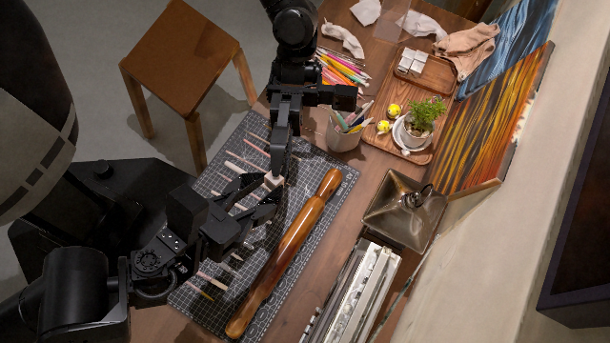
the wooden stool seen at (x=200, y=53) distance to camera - 1462mm.
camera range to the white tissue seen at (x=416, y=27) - 1150mm.
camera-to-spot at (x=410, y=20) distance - 1156mm.
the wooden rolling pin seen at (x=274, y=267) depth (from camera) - 875mm.
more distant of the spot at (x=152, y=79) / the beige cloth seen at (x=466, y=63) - The spot at (x=152, y=79).
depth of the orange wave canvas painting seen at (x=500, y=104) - 835mm.
